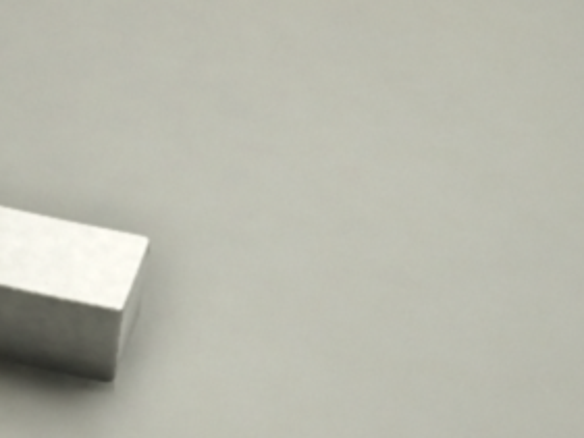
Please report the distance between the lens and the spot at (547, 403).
25.2 cm.
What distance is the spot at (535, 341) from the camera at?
26.3 cm.
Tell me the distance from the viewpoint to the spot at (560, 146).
31.0 cm.
